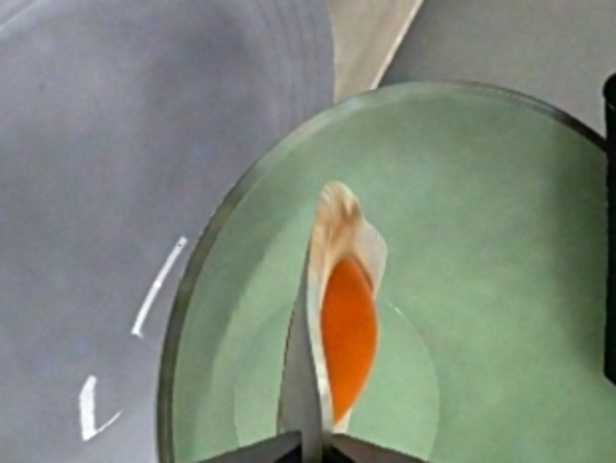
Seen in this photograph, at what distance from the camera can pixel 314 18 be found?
1.343 feet

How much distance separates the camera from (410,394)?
1.074 feet

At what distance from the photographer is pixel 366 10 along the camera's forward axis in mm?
505

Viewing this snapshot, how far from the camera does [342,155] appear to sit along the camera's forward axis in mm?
281

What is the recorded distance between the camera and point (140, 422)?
432 mm

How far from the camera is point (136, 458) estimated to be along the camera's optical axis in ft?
1.42

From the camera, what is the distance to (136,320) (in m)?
0.43

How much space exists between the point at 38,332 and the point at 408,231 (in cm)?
14.7

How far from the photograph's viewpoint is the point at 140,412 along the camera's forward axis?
431 millimetres

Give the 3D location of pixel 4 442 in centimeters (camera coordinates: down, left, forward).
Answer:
(6.3, 9.2, 39.7)

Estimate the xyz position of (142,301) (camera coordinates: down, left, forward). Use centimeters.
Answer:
(2.3, 5.6, 43.4)

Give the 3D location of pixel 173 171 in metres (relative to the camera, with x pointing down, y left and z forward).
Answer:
(-0.020, 0.045, 0.426)

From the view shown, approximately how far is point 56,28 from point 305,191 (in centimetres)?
10.8

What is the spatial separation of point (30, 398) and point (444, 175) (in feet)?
0.57

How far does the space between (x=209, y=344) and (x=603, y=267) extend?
0.307 ft

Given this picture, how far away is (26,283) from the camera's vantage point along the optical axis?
39.2cm
